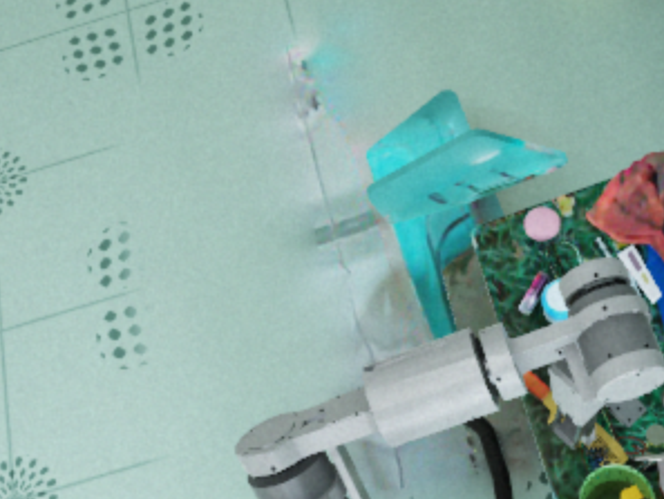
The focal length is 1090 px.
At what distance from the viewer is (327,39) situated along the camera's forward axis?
2650 millimetres

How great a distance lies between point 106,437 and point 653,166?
52.91 inches

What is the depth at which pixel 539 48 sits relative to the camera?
2.50 metres

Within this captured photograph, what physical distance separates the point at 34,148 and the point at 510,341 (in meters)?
2.05

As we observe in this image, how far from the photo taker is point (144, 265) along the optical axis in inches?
97.43

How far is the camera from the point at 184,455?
2.24m

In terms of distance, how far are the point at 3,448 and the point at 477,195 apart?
1.28 m

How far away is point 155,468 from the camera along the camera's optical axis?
7.361 ft

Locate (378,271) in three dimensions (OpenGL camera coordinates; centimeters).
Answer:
(10.2, -4.8, -233.1)

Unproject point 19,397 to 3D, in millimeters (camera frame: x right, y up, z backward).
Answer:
(-672, -319, -2394)

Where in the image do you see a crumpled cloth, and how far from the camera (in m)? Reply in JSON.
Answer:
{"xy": [627, 206], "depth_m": 1.426}

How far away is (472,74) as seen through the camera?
250.7cm

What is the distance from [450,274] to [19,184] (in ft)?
3.54

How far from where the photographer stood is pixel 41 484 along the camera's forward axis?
2.29 metres

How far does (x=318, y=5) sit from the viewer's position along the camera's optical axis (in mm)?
2704

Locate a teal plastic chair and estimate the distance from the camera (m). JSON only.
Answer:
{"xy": [432, 182], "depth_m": 1.508}
